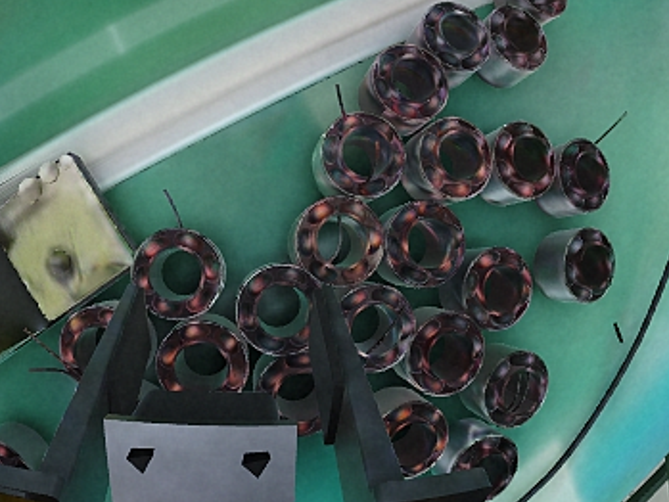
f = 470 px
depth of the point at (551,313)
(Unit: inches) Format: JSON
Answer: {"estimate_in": 11.4}
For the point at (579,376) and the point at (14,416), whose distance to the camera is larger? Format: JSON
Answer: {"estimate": "point at (579,376)"}
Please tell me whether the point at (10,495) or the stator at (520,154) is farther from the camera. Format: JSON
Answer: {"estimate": "stator at (520,154)"}
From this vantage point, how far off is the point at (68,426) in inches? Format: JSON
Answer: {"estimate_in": 4.0}
